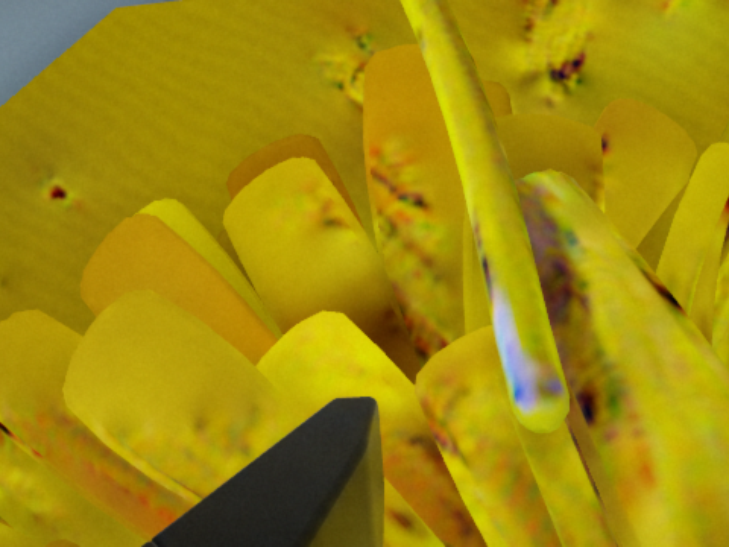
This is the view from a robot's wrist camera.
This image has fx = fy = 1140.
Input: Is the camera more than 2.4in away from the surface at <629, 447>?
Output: yep
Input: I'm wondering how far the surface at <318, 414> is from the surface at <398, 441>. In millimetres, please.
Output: 99mm
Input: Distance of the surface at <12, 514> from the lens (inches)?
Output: 8.9in
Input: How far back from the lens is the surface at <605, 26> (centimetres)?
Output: 30.8cm
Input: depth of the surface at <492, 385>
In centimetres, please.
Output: 16.9cm
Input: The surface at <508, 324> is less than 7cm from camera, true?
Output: nope
